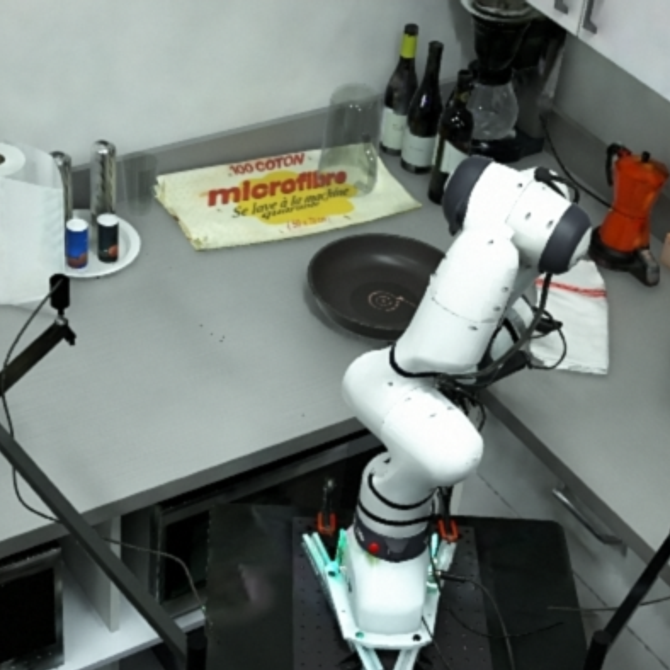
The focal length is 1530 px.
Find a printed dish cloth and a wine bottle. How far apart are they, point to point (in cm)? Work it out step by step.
Printed dish cloth: at (216, 216), depth ≈ 315.1 cm
Wine bottle: at (429, 94), depth ≈ 325.1 cm
Difference across the image ≈ 52.0 cm
Depth difference = 325.1 - 315.1 = 10.0 cm
Straight-line distance = √(difference across the image² + depth difference²) = √(52.0² + 10.0²) = 53.0 cm
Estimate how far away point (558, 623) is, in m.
2.45
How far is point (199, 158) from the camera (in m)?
3.22
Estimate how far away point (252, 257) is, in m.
3.07
